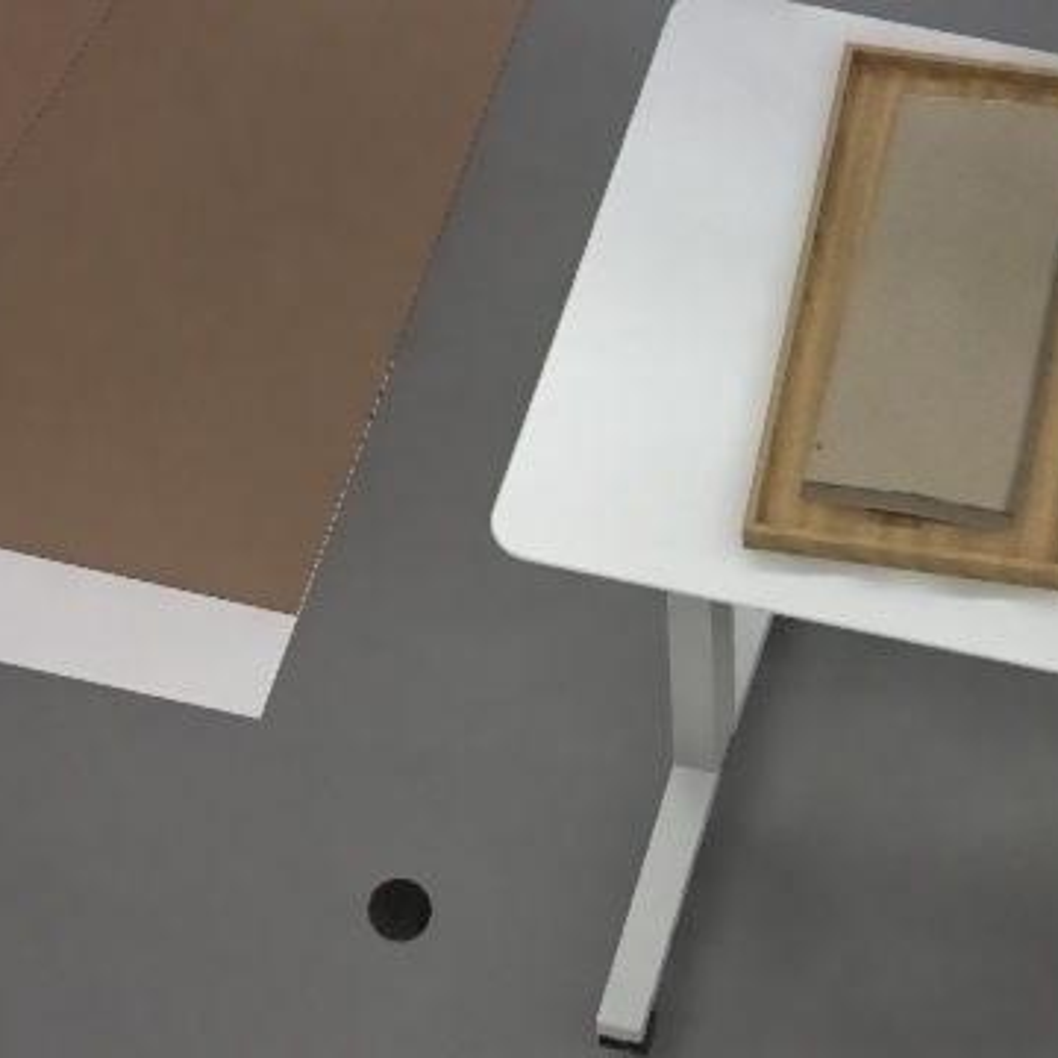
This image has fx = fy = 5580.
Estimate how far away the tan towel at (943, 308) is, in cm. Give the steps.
True size ~ 17.0 cm
Endpoints: (852, 285), (1054, 336)
Size in the image = sqrt((1054 - 852)**2 + (336 - 285)**2) = 208 px
Distance from the camera = focal length * true size / size in the image = 5580 * 17.0 / 208 = 456.1 cm
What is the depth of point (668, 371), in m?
4.47
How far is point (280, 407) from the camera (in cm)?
540.2
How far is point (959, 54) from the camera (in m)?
4.66
